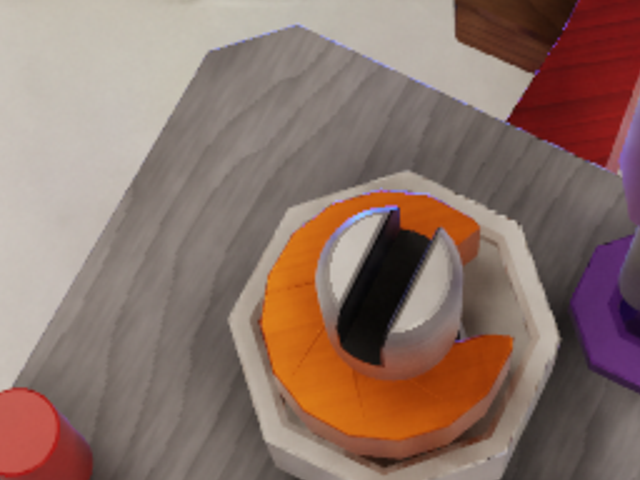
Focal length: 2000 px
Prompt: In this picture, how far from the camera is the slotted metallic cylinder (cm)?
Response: 19.8 cm

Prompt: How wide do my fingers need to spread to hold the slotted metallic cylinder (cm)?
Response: 1.4 cm

